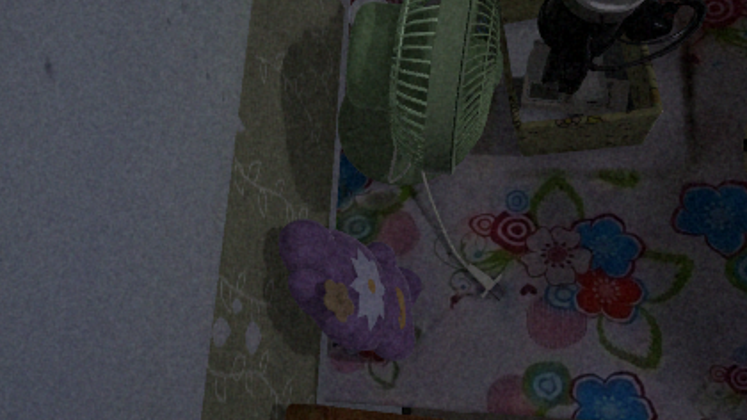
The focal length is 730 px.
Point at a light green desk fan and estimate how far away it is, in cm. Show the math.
Pixel: (415, 68)
Edges: (347, 55), (501, 77)
Size in the image = sqrt((501 - 347)^2 + (77 - 55)^2) = 156 px
Real size: about 15.4 cm
Distance from the camera = focal length * real size / size in the image = 730 * 15.4 / 156 = 72.1 cm
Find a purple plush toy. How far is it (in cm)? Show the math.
Pixel: (377, 303)
Edges: (331, 339), (361, 243)
Size in the image = sqrt((361 - 331)^2 + (339 - 243)^2) = 101 px
Real size: about 11.2 cm
Distance from the camera = focal length * real size / size in the image = 730 * 11.2 / 101 = 81.0 cm
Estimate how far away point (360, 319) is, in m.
0.747
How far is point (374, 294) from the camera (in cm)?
76.6
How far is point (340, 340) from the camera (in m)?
0.746
